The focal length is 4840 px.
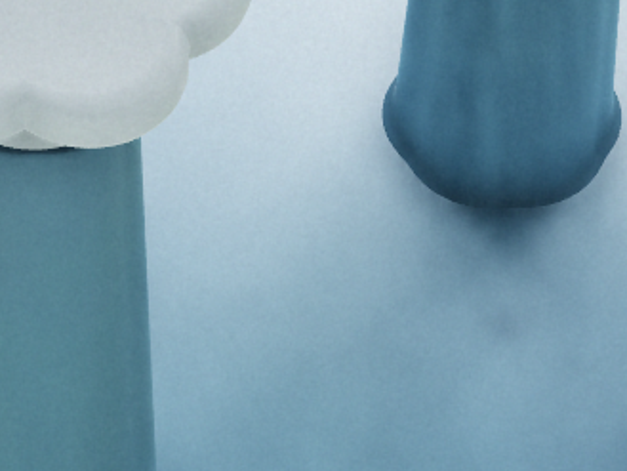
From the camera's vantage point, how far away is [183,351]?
507mm

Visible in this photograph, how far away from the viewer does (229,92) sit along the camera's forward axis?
527mm

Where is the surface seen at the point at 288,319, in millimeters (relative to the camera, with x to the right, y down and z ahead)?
(-3, 9, 510)

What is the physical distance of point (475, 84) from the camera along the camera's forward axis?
0.505m

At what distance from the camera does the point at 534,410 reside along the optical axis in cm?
50.4

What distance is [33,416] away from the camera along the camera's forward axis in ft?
1.311

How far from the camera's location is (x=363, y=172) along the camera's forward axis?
52.1 cm

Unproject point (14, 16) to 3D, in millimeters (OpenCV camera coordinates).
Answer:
(-22, -16, 361)

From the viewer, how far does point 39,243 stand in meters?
0.381

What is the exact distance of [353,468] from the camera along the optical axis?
49.9cm

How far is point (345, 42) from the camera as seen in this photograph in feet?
1.743

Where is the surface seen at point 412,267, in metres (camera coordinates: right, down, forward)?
(0.011, 0.003, 0.514)
